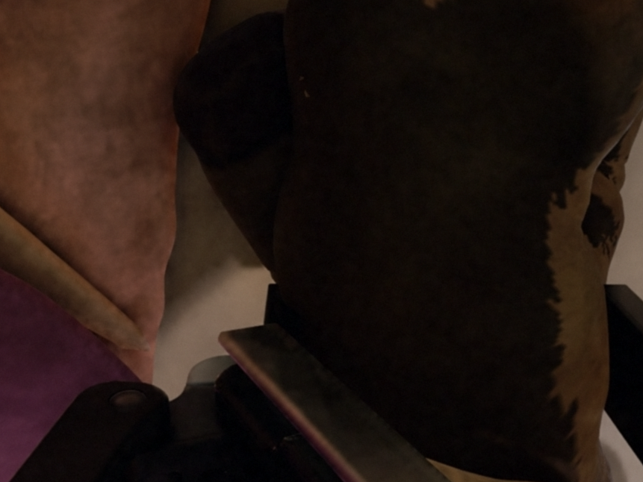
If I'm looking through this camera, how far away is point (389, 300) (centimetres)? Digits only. 13.3
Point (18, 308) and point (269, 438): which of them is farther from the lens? point (18, 308)
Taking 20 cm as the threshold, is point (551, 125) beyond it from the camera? no
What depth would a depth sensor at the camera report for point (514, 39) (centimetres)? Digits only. 12.1
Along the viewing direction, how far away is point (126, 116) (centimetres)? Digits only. 16.0
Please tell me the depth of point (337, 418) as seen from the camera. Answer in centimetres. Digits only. 9.5
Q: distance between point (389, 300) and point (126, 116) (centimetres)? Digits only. 6.8
